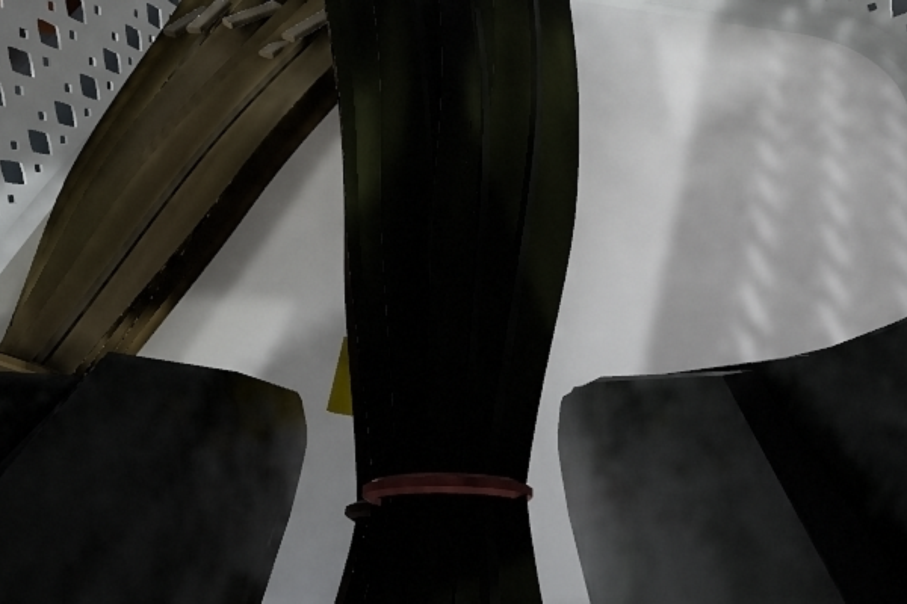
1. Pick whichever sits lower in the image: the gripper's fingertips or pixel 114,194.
the gripper's fingertips
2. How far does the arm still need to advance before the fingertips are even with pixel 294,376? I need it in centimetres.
3.5 centimetres
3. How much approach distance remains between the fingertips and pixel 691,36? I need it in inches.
5.1 inches
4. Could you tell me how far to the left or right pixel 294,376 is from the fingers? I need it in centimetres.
3.2 centimetres left
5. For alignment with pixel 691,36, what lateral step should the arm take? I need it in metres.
0.080 metres right
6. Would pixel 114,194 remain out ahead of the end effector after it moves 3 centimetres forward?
yes
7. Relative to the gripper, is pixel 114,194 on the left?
yes
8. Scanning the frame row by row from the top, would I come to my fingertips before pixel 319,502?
yes
